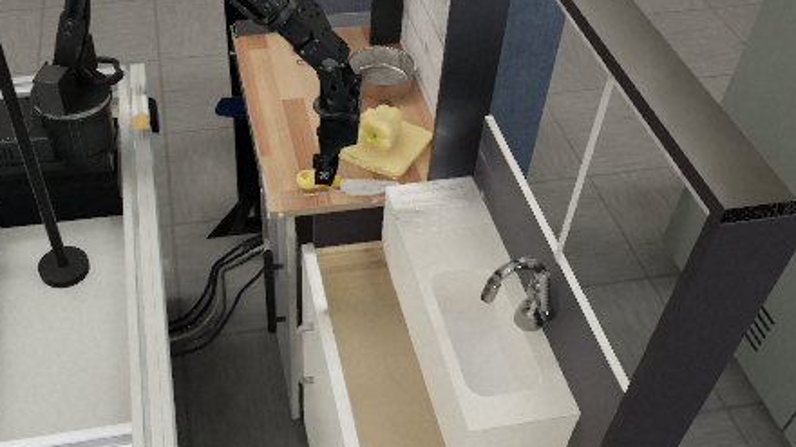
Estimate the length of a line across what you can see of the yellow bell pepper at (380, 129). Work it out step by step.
Real size ≈ 6.2 cm
Endpoints: (380, 104), (380, 150)
Size in pixels = 150 - 104 = 46 px
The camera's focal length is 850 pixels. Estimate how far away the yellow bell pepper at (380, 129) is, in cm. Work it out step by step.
Distance from the camera = focal length * real size / size in pixels = 850 * 6.2 / 46 = 114.6 cm
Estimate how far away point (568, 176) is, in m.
1.872
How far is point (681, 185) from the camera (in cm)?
185.4
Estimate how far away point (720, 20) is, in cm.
231.5
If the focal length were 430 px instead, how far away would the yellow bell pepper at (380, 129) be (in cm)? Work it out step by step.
Distance from the camera = focal length * real size / size in pixels = 430 * 6.2 / 46 = 58.0 cm
